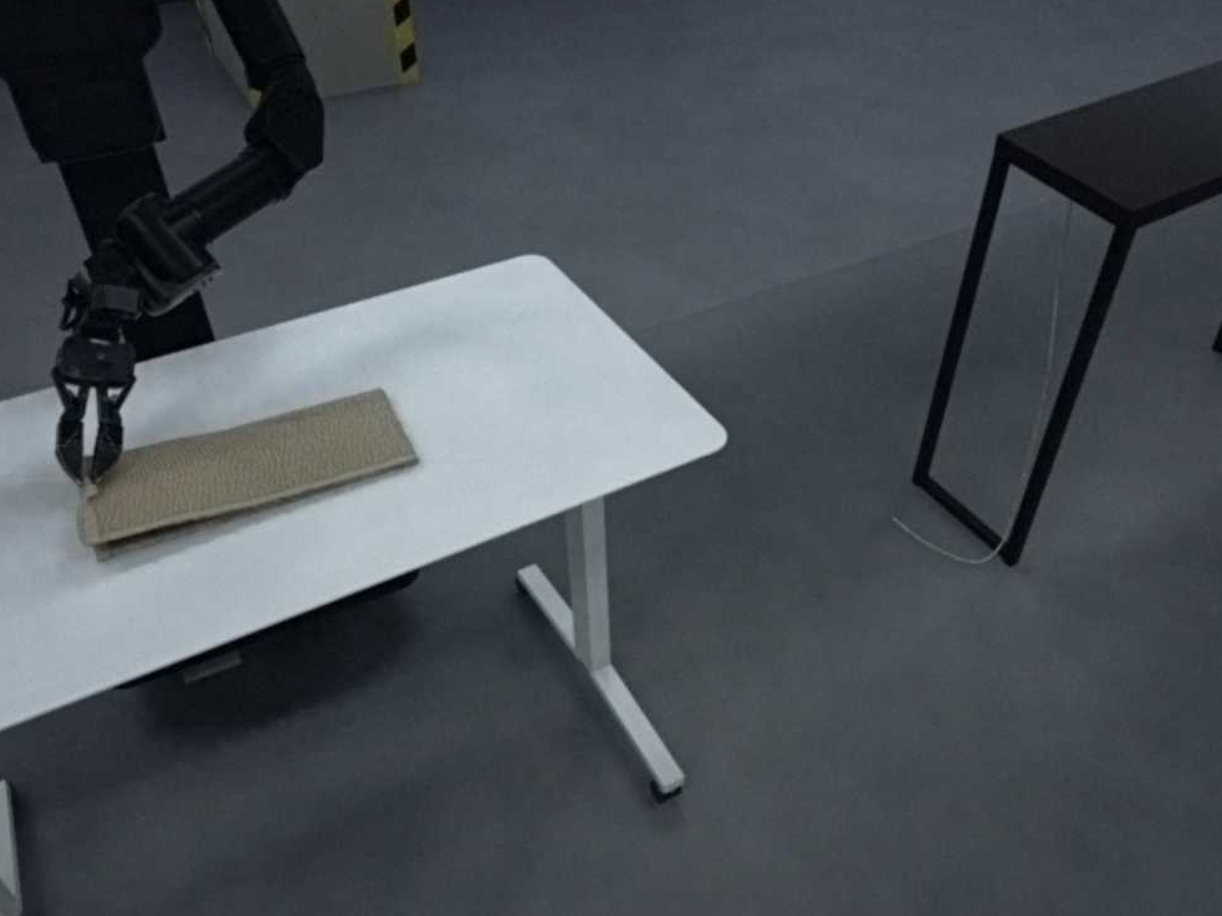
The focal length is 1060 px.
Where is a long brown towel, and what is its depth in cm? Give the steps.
Pixel: (233, 487)
Edges: (77, 513), (396, 416)
Size in the image = √((396 - 77)² + (513 - 416)²) = 333 px
True size ≈ 39.6 cm
Distance = focal length × true size / size in the image = 1060 × 39.6 / 333 = 126.1 cm
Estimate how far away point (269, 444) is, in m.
1.373
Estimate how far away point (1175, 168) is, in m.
1.900
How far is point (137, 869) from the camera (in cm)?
178.2
